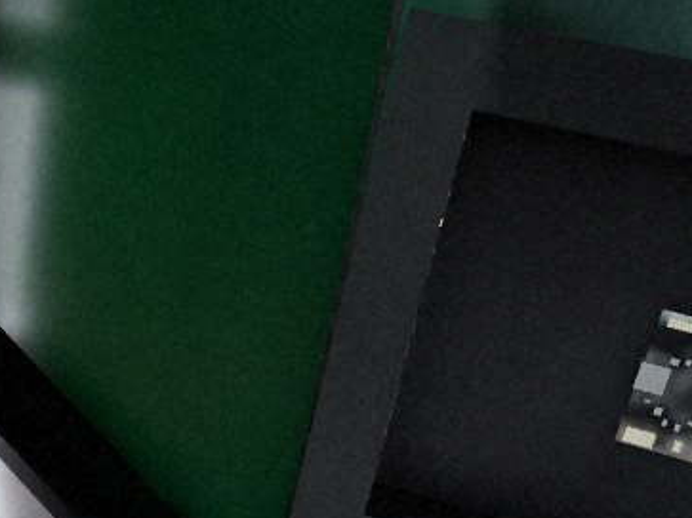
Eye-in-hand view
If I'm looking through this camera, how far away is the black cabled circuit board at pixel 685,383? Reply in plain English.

Roughly 22.2 cm.

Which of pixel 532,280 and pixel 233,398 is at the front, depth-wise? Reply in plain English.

Pixel 532,280 is closest.

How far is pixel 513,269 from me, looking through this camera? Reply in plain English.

22.5 cm.

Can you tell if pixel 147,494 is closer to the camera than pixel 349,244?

no

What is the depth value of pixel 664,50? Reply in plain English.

I'd say 22.0 cm.

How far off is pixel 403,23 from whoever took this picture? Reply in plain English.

Roughly 22.7 cm.

